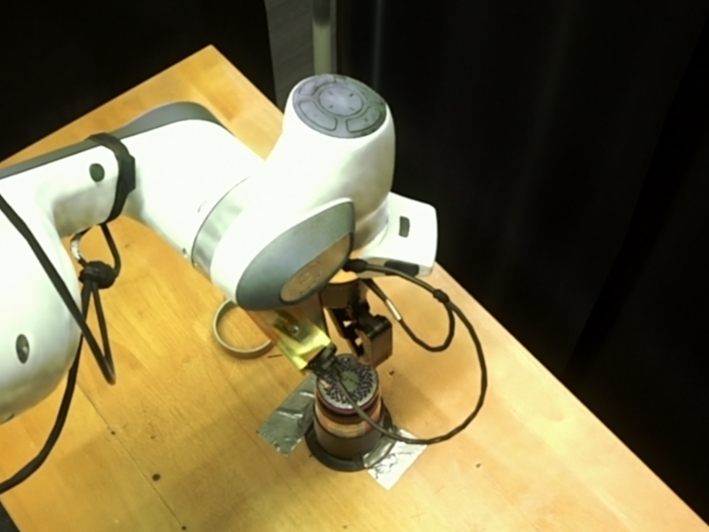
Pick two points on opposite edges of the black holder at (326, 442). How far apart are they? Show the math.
True size ≈ 7.7 cm
Edges: (308, 427), (365, 455)
Size in the image = √((365 − 308)² + (455 − 427)²) = 64 px
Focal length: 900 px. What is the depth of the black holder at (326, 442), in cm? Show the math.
Distance = focal length × true size ÷ size in the image = 900 × 7.7 ÷ 64 = 108.3 cm
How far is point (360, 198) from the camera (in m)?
0.669
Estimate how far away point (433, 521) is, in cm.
101.2
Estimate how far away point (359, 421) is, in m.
0.959
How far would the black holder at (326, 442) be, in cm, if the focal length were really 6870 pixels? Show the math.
Distance = focal length × true size ÷ size in the image = 6870 × 7.7 ÷ 64 = 826.5 cm
